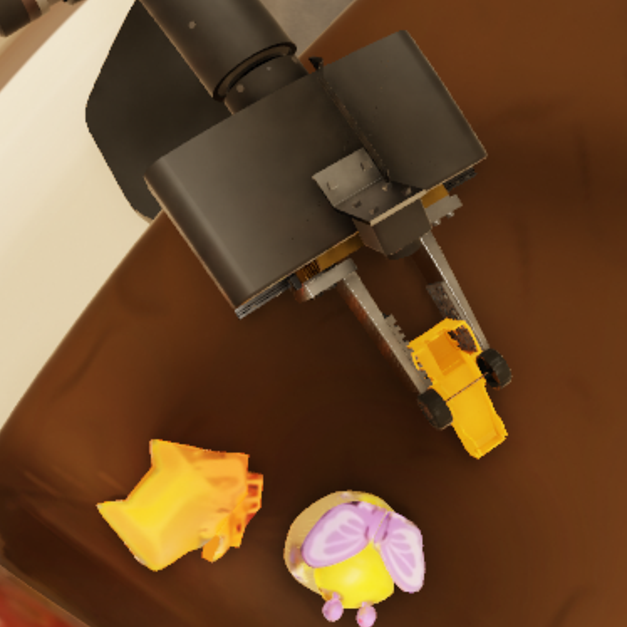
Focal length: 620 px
Find the depth of the butterfly toy @ [329, 538]. [millimetres]
258 millimetres.
Guess how far point [435, 347] is from the lens. [millimetres]
317 millimetres.
Quick one: depth of point [250, 151] (millimetres)?
267 millimetres.
